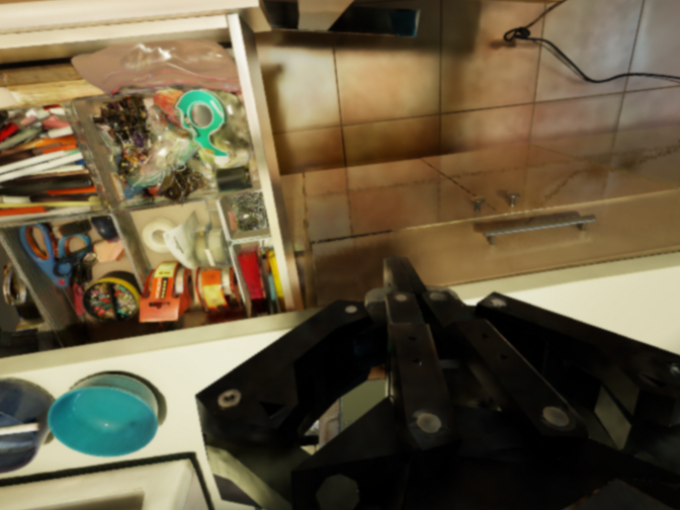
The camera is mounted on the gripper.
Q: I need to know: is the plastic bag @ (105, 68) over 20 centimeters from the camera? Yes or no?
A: yes
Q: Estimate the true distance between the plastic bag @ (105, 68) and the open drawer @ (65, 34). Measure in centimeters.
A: roughly 5.5 centimeters
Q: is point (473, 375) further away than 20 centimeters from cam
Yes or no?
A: no
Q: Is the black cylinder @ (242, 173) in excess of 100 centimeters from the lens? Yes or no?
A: no
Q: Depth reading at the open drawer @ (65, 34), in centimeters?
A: roughly 35.7 centimeters
